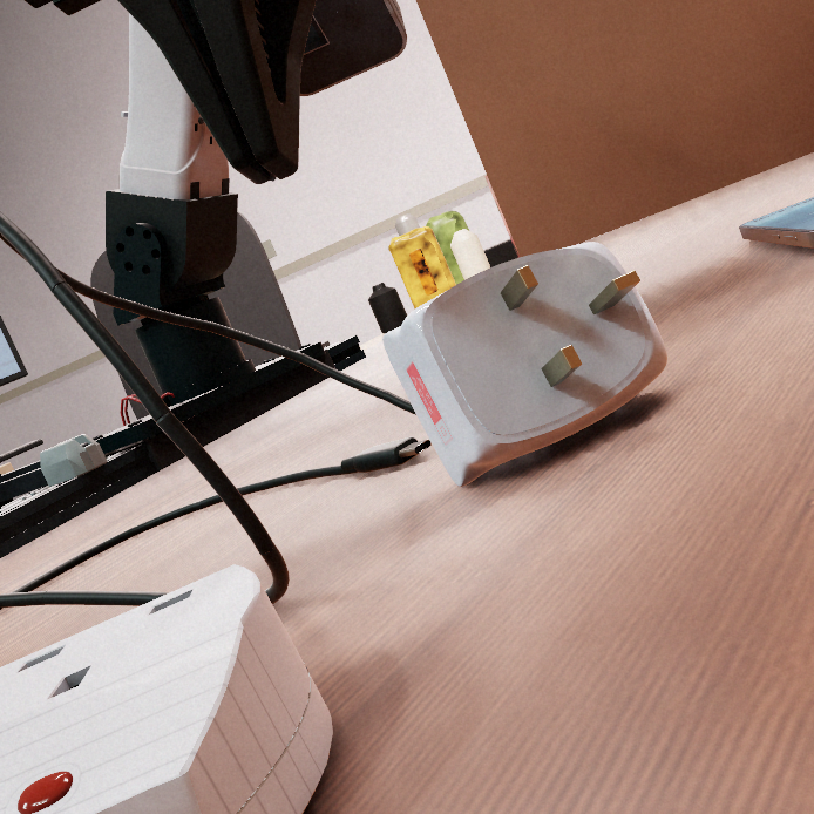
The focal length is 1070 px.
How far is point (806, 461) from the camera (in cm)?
19.5
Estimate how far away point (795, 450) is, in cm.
20.3
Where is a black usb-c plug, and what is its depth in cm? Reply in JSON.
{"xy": [386, 454], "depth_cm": 35.1}
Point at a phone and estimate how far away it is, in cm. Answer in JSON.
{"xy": [787, 228], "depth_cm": 45.9}
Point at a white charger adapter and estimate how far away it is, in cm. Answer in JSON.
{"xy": [594, 337], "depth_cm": 27.8}
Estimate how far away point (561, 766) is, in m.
0.127
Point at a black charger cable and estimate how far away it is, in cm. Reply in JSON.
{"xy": [231, 496], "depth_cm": 21.2}
